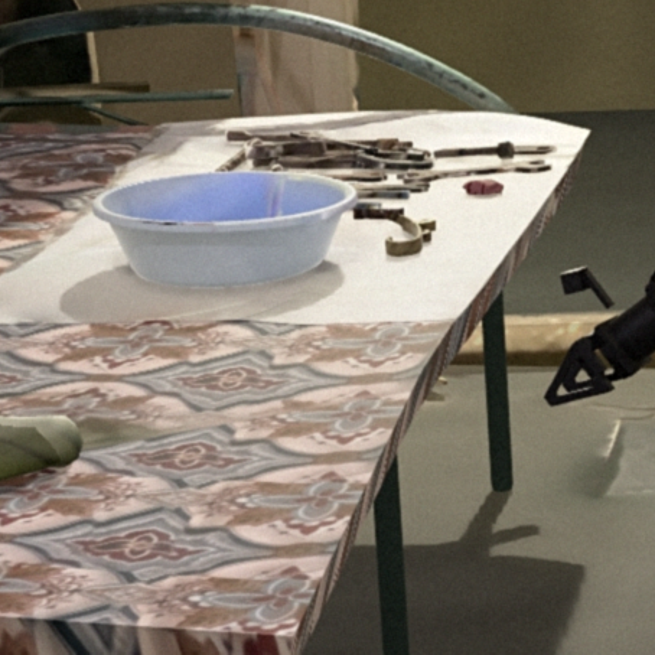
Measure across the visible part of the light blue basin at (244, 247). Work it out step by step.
True span ~ 26.6 cm
Opposite edges: (112, 230), (335, 230)
Span in pixels = 335 - 112 = 223 px
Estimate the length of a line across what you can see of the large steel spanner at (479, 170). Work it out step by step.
True span ~ 20.6 cm
Opposite edges: (396, 178), (552, 164)
Span in pixels = sqrt((552 - 396)**2 + (178 - 164)**2) = 157 px
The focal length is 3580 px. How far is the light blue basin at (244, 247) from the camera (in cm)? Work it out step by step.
Distance = focal length * true span / span in pixels = 3580 * 26.6 / 223 = 427.0 cm
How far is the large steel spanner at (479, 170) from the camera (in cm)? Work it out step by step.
Distance = focal length * true span / span in pixels = 3580 * 20.6 / 157 = 469.7 cm
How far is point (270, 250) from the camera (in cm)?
421.2
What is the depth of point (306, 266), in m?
4.264
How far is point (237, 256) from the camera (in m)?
4.204
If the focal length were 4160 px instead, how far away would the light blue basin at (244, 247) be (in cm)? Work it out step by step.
Distance = focal length * true span / span in pixels = 4160 * 26.6 / 223 = 496.2 cm
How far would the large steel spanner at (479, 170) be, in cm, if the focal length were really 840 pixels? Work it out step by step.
Distance = focal length * true span / span in pixels = 840 * 20.6 / 157 = 110.2 cm
